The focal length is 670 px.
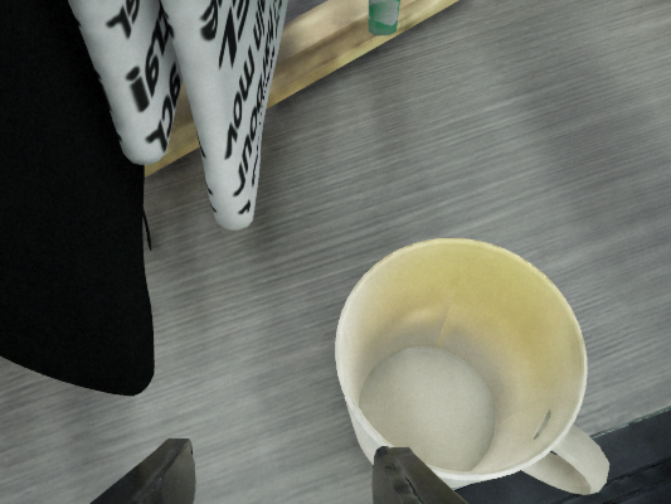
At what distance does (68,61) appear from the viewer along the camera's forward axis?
16.7 centimetres

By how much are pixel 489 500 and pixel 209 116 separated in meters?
0.219

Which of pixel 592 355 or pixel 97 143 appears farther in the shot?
pixel 592 355

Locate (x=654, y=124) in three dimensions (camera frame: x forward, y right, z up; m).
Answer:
(0.378, 0.178, 0.071)

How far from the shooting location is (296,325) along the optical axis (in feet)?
1.085

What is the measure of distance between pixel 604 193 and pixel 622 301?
0.062m

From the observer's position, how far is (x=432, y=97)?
1.273 ft

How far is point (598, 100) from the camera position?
15.17 inches

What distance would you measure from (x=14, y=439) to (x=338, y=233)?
0.606 ft

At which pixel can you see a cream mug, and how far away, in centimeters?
(489, 407), 30.9 centimeters

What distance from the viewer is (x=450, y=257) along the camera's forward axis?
0.793 feet

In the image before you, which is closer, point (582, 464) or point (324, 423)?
point (582, 464)

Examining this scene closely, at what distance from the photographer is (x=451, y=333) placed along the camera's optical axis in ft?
0.986

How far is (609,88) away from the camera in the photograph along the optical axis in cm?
38.9

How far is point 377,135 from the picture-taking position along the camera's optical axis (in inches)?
14.87

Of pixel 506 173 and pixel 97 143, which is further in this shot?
pixel 506 173

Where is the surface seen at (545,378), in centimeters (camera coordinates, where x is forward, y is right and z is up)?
(24.5, 7.6, -4.6)

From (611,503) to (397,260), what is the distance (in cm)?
17.6
